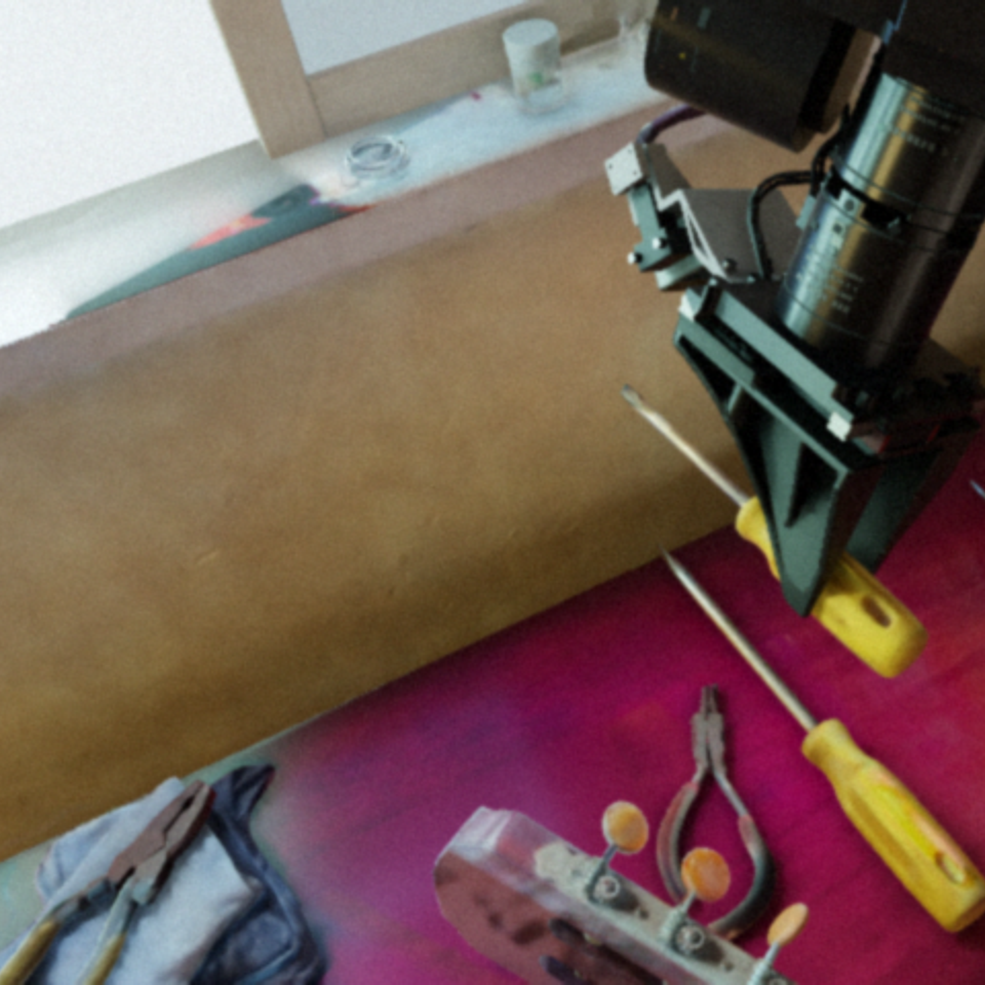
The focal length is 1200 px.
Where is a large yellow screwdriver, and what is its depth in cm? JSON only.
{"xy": [922, 854], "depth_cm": 55.4}
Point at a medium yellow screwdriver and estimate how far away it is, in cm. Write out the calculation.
Location: (856, 616)
Edges: (829, 583), (915, 662)
Apparent span = √((915 - 829)² + (662 - 583)²) = 117 px
True span ≈ 4.4 cm
Depth = focal length · true span / apparent span = 1200 · 4.4 / 117 = 45.1 cm
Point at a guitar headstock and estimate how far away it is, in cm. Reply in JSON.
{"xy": [565, 918], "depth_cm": 44.9}
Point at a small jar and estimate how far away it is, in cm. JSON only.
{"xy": [548, 89], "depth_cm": 58.7}
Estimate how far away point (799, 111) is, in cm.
39.3
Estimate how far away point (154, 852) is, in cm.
58.5
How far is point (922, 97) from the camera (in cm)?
37.5
